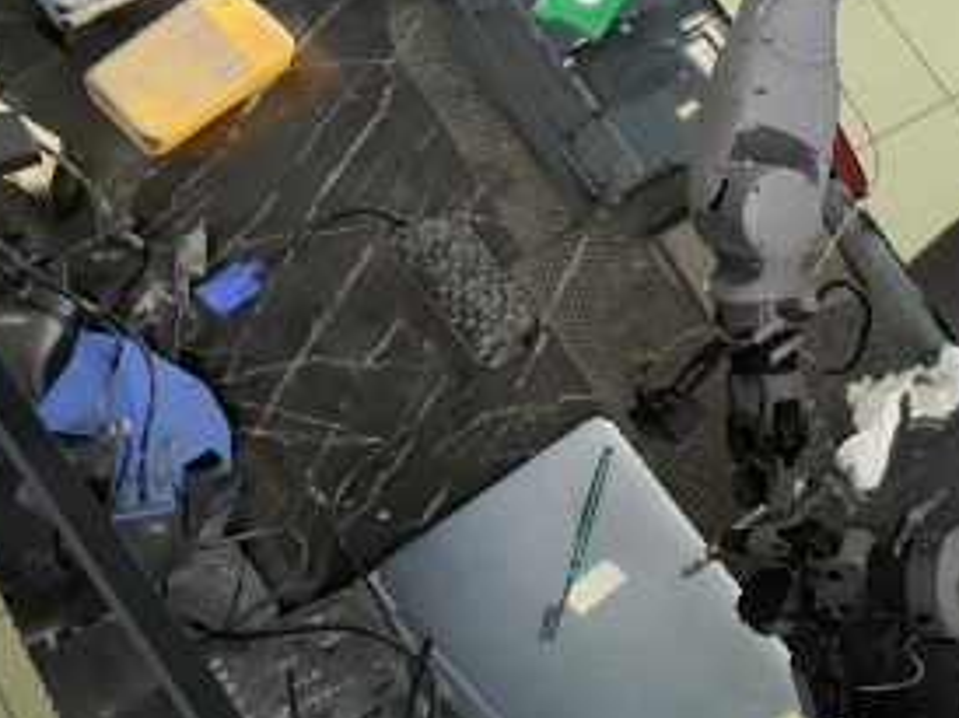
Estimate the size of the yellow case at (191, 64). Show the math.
Actual size ≈ 17.1 cm
Opposite edges: (112, 121), (265, 13)
Size in the image = √((265 - 112)² + (121 - 13)²) = 187 px
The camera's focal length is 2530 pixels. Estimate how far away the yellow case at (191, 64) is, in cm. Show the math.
Depth = focal length × actual size / size in the image = 2530 × 17.1 / 187 = 231.4 cm
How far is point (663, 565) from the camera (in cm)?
215.3
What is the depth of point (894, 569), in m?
1.970
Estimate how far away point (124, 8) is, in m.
2.358
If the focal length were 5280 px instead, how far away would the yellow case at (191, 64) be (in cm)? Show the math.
Depth = focal length × actual size / size in the image = 5280 × 17.1 / 187 = 482.8 cm
